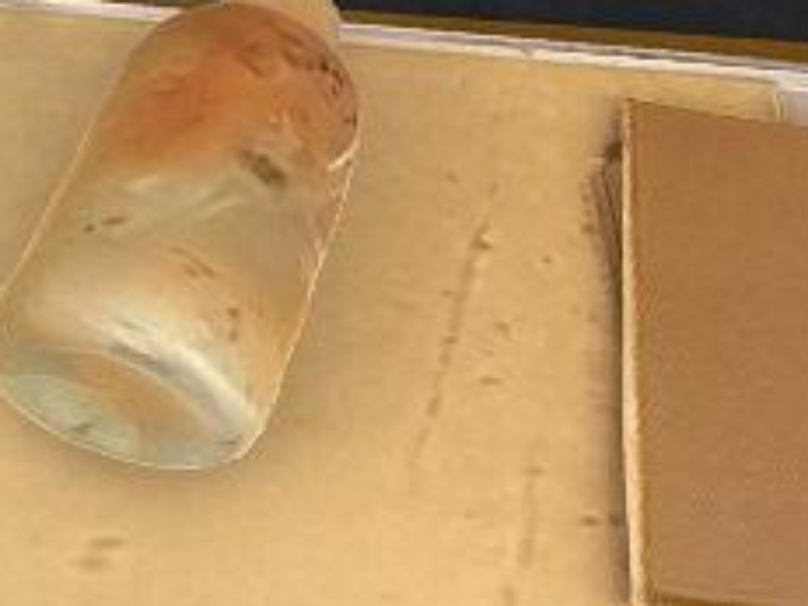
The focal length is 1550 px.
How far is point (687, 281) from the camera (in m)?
0.380
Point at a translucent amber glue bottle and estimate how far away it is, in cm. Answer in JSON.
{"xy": [96, 320], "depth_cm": 29.6}
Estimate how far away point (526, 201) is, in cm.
39.7
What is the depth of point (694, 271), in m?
0.381
